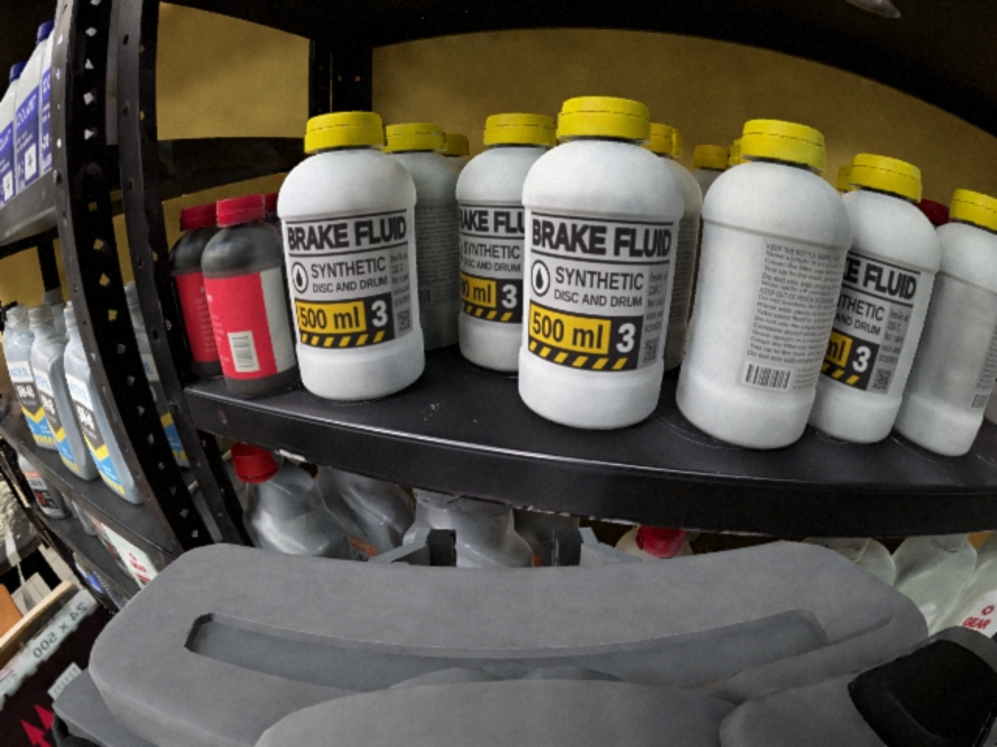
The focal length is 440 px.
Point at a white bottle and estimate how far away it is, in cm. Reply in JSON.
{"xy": [612, 296], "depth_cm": 17.9}
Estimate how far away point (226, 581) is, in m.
0.092
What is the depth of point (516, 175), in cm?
21.8
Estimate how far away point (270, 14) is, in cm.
26.0
